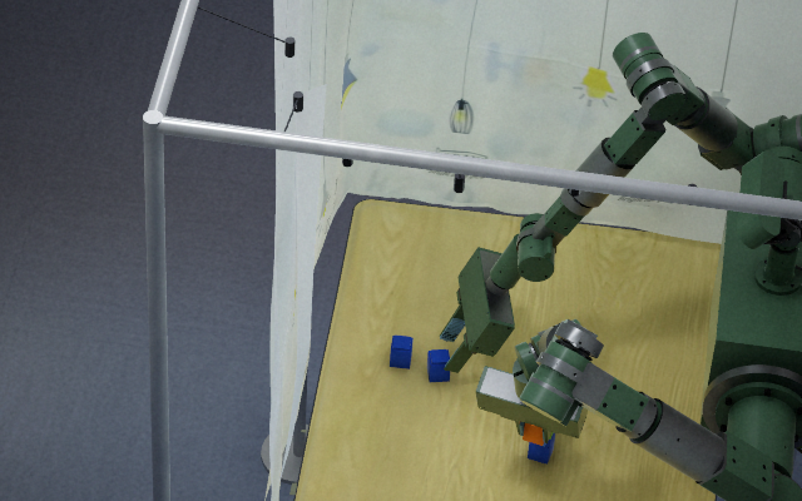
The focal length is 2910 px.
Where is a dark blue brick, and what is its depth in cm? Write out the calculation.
Location: (436, 363)
Opposite edges: (438, 349), (438, 382)
Span in pixels = 382 - 349 = 33 px
True span ≈ 5.1 cm
Depth = focal length × true span / span in pixels = 2910 × 5.1 / 33 = 449.7 cm
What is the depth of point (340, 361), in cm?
453.5
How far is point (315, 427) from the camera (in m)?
4.439
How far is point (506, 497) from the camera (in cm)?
436.0
